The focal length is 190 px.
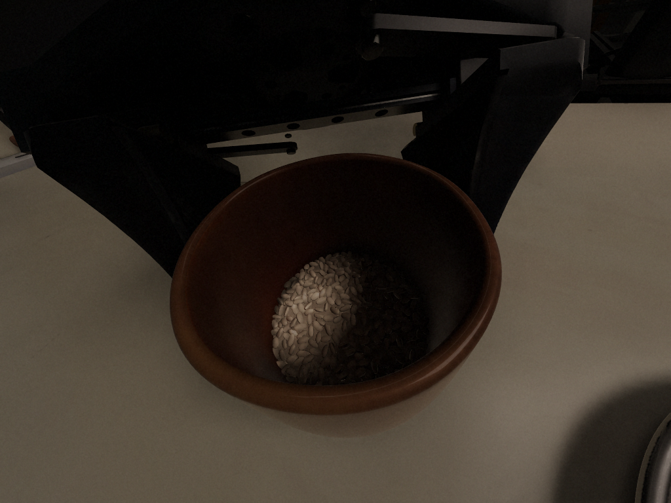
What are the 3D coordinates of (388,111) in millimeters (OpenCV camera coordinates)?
(18, -47, 65)

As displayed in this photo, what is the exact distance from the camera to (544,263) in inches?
4.77

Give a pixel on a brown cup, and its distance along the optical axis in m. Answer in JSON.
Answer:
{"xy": [326, 290], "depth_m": 0.083}

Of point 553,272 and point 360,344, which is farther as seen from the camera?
point 553,272

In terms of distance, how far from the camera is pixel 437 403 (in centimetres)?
8.5

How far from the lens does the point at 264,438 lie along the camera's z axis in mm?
85

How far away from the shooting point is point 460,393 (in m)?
0.086

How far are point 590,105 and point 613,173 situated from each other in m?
0.197

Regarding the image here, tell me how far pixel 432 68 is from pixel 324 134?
0.997ft

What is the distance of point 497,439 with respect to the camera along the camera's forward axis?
0.247 feet

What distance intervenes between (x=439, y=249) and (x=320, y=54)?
0.064m

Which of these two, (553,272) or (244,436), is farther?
(553,272)

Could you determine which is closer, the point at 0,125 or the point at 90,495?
the point at 90,495

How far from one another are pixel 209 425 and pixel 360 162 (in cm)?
13.0

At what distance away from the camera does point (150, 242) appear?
0.169 ft

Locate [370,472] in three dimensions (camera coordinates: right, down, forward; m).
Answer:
(0.013, 0.084, 0.074)

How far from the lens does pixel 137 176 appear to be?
0.044m

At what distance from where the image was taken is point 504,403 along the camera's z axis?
82mm
